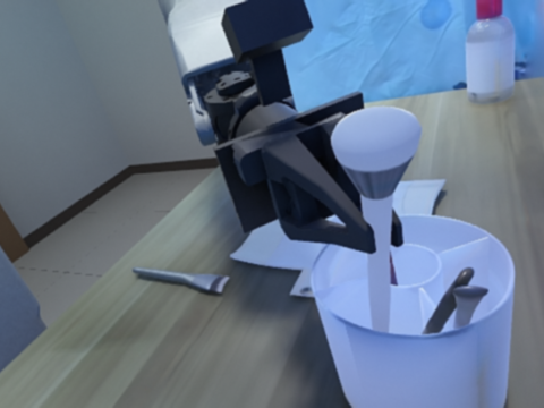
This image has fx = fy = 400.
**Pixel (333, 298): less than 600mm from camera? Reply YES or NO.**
YES

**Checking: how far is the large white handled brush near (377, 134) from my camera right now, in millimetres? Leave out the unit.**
147

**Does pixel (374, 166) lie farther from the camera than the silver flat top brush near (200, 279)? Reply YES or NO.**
NO

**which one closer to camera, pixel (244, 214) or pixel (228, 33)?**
pixel (228, 33)

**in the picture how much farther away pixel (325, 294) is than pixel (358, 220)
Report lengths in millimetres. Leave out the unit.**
76

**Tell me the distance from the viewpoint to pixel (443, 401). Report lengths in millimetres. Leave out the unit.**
233

